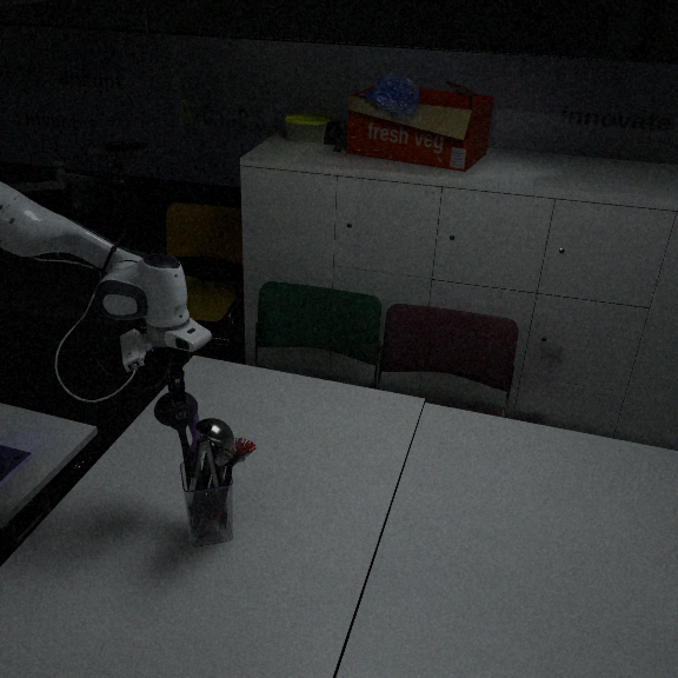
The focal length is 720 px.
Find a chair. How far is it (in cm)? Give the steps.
Pixel: (434, 349)
Endpoints: (380, 347), (514, 369)
Span in pixels = sqrt((514 - 380)**2 + (369 - 347)**2) = 136 px
Real span ~ 47.8 cm
Distance = focal length * real span / span in pixels = 720 * 47.8 / 136 = 253.1 cm
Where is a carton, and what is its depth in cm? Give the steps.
Pixel: (453, 137)
Endpoints: (348, 110), (489, 131)
Span in pixels = sqrt((489 - 348)**2 + (131 - 110)**2) = 143 px
Real span ~ 55.8 cm
Distance = focal length * real span / span in pixels = 720 * 55.8 / 143 = 281.0 cm
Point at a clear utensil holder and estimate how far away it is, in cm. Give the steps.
Pixel: (204, 509)
Endpoints: (184, 505), (232, 498)
Span in pixels = sqrt((232 - 184)**2 + (505 - 498)**2) = 49 px
Real span ~ 10.2 cm
Distance = focal length * real span / span in pixels = 720 * 10.2 / 49 = 149.9 cm
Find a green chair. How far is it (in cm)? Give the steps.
Pixel: (351, 331)
Endpoints: (255, 322), (381, 343)
Span in pixels = sqrt((381 - 255)**2 + (343 - 322)**2) = 128 px
Real span ~ 49.0 cm
Distance = focal length * real span / span in pixels = 720 * 49.0 / 128 = 275.6 cm
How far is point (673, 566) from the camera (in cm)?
157.8
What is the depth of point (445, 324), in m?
2.565
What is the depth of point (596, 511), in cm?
172.5
